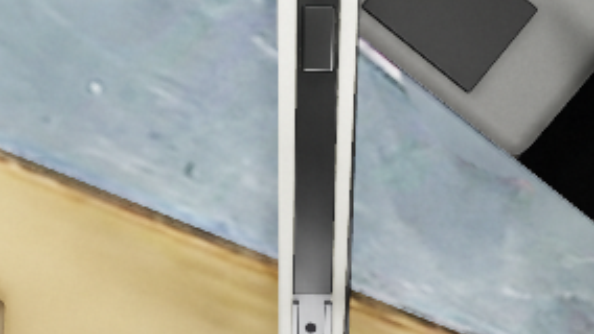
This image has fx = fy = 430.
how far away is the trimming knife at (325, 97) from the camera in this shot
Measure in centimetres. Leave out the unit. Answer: 10.4
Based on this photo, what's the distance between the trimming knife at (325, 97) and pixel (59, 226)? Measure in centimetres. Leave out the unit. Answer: 7.9
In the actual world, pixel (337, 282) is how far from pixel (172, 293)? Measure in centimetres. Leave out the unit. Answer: 4.6
